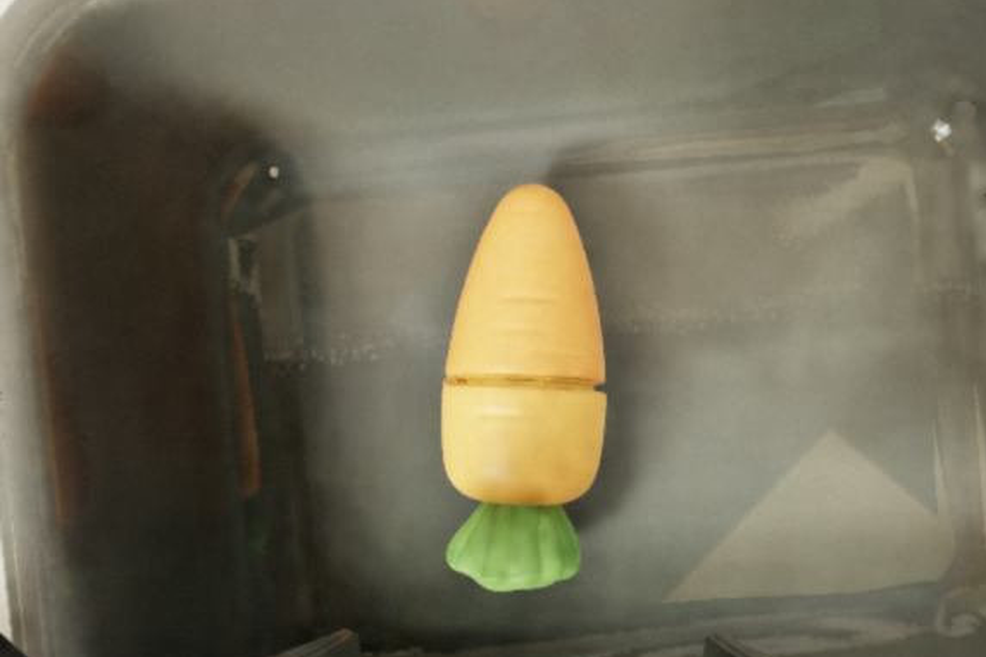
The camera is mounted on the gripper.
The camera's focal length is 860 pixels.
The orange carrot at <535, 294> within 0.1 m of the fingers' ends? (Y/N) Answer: Y
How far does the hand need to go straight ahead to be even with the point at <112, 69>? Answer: roughly 0.066 m
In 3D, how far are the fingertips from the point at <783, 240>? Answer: roughly 0.121 m
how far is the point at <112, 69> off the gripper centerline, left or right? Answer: left 0.082 m
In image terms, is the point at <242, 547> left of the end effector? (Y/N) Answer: Y
